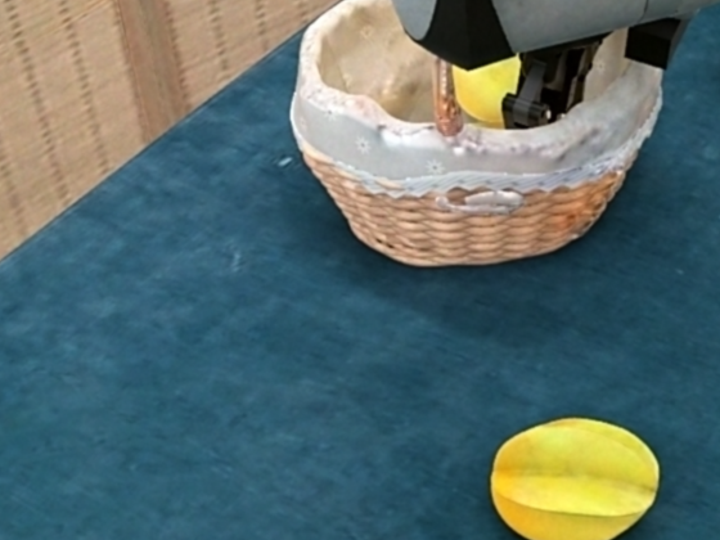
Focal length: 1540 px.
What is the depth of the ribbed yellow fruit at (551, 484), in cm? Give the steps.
Real size ≈ 8.6 cm
Edges: (491, 484), (657, 484)
Apparent size = 657 - 491 = 166 px
Distance = focal length * real size / apparent size = 1540 * 8.6 / 166 = 79.8 cm
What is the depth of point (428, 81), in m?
1.07
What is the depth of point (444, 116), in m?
0.91
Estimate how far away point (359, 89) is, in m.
1.05
